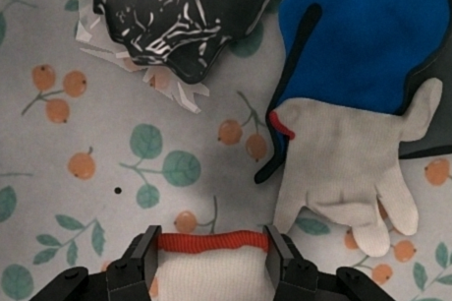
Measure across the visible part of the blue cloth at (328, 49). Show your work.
Real size ≈ 13.0 cm
Edge pixels: (279, 6), (401, 114)
Size in pixels = √((401 − 279)² + (114 − 6)²) = 163 px
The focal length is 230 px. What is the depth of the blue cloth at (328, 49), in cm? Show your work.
Depth = focal length × real size ÷ size in pixels = 230 × 13.0 ÷ 163 = 18.3 cm
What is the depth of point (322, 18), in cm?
18.3
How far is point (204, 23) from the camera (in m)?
0.18
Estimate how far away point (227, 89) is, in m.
0.20
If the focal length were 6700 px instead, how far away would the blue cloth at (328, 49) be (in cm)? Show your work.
Depth = focal length × real size ÷ size in pixels = 6700 × 13.0 ÷ 163 = 534.4 cm
